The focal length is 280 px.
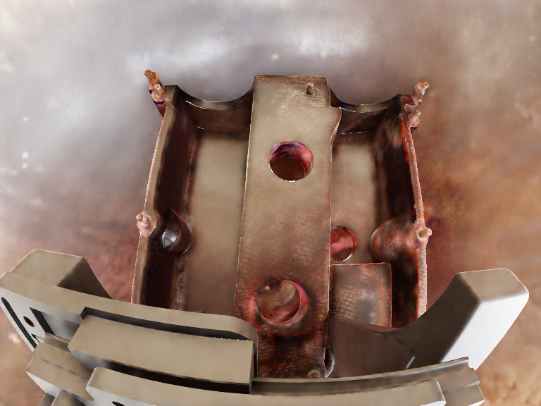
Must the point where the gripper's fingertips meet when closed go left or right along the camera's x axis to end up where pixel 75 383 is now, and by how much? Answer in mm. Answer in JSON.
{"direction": "left", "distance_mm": 30}

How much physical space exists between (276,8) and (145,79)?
13.4 centimetres

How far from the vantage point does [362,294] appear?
0.566 ft

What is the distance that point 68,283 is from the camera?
1.77 inches

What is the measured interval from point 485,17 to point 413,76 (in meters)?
0.091

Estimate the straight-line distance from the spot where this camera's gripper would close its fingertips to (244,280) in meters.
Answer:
0.029

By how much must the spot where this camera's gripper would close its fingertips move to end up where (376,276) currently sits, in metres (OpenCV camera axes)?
(0.074, -0.018, 0.024)

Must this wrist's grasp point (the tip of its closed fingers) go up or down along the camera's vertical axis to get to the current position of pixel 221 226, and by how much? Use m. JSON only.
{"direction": "up", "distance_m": 0.050}

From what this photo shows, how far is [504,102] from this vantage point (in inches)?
6.53

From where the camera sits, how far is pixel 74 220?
0.224 meters

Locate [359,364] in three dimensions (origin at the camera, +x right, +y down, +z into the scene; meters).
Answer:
(0.037, 0.068, 0.098)

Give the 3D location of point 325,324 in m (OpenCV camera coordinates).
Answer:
(0.032, 0.069, 0.145)

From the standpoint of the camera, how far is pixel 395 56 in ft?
0.677

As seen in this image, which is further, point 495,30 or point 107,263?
point 107,263

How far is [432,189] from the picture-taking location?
9.71 inches

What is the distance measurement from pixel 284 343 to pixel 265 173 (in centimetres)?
10.3

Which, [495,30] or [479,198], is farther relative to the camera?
[479,198]

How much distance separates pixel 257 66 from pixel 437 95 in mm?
171

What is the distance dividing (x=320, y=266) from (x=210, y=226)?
0.103 m

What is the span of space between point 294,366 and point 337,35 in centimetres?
25.9

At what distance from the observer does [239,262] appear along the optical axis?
0.512ft

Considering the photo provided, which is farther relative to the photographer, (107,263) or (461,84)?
(107,263)

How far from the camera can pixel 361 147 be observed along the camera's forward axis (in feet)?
0.773

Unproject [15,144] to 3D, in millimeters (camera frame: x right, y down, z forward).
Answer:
(-224, -51, 165)

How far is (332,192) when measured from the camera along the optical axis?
228 mm
